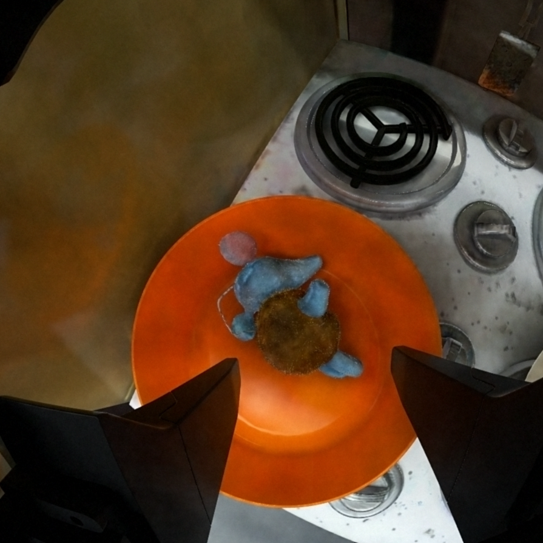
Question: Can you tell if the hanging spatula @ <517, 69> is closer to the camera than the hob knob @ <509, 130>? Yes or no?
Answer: Yes.

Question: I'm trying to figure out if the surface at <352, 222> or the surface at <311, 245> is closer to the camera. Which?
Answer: The surface at <352, 222>.

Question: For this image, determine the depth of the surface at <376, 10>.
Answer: About 7.6 inches.

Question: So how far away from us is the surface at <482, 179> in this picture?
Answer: About 7.5 inches.

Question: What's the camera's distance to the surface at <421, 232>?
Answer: About 7.6 inches.

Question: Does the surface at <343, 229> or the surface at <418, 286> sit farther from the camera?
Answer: The surface at <343, 229>.

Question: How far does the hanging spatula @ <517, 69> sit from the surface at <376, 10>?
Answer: About 5.3 inches.

